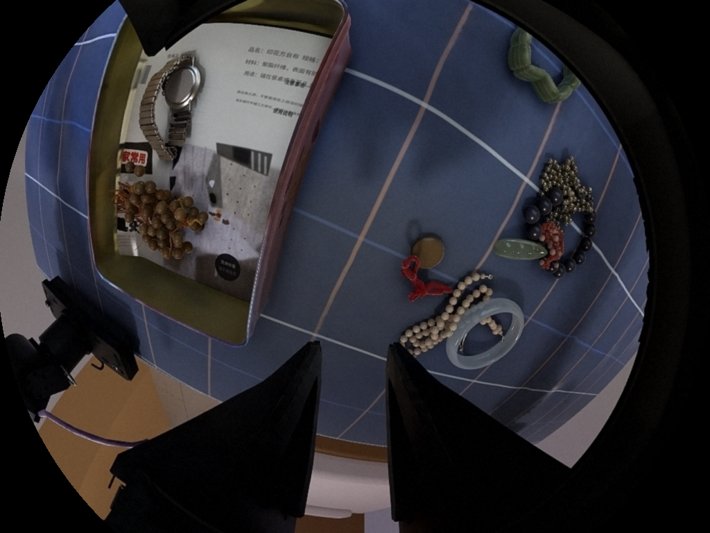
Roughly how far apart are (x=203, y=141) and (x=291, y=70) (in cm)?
7.4

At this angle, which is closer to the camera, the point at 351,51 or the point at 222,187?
the point at 351,51

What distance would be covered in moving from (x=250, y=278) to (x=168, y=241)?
0.230 ft

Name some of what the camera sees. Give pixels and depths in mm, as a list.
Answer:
- metal tin box [104, 168]: 102 mm
- red cord pendant [430, 258]: 164 mm
- silver metal band watch [190, 76]: 99 mm
- green jade pendant [518, 250]: 150 mm
- dark bead bracelet [546, 204]: 134 mm
- green jade bracelet [566, 87]: 89 mm

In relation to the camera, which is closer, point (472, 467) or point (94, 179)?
point (472, 467)

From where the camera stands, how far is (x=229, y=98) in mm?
117

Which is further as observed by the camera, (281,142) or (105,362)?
(105,362)

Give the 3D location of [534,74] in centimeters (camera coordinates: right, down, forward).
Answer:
(11.2, -12.0, 9.1)

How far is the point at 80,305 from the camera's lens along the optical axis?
6.80 inches

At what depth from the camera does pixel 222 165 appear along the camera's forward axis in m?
0.137

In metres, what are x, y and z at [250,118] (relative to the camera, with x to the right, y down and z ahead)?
(-0.064, -0.091, 0.124)

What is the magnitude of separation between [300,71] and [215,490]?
17.3 centimetres

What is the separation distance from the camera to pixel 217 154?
0.134m

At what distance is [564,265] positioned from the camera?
0.161 m

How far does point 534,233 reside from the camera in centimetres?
14.5

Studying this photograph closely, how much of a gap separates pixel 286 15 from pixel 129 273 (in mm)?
218

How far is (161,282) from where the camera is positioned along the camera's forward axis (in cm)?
15.8

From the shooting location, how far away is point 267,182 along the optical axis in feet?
0.471
